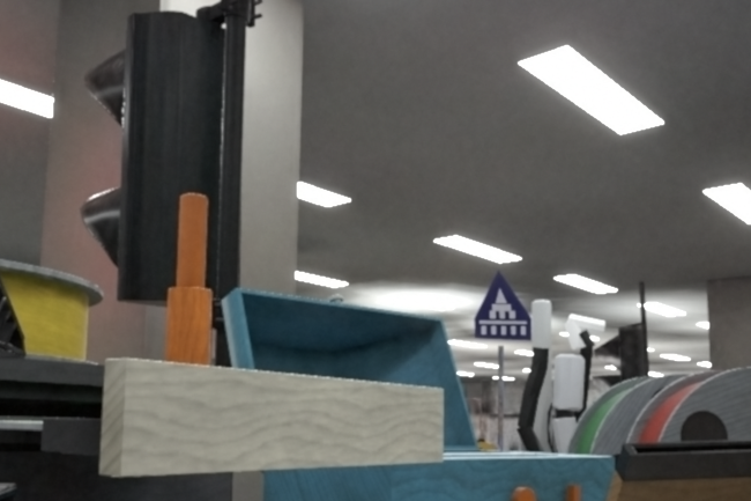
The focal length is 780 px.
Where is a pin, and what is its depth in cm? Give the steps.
Position in the image: (188, 270)
Edges: (190, 286), (194, 194)
Apparent span = √((194 - 190)² + (286 - 194)²) = 92 px
Actual span ≈ 4.9 cm
Depth = focal length × actual span / apparent span = 780 × 4.9 / 92 = 41.5 cm
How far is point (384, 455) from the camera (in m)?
0.25
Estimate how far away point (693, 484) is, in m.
0.32
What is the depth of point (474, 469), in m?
0.42
